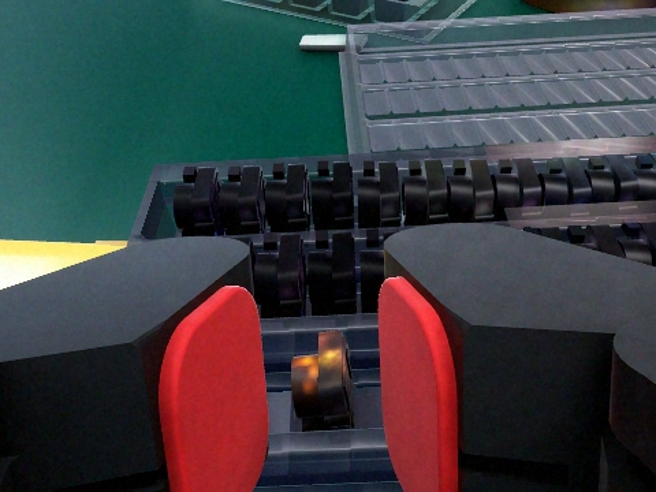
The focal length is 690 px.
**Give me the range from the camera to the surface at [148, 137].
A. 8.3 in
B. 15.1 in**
B.

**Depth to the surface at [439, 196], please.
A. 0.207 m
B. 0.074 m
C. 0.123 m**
A.

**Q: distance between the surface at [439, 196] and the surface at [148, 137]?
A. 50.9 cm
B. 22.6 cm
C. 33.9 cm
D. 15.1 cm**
B.

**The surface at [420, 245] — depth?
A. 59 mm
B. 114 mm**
B.

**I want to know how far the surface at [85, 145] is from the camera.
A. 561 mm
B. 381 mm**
B.

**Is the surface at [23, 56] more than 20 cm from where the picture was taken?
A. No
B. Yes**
B.

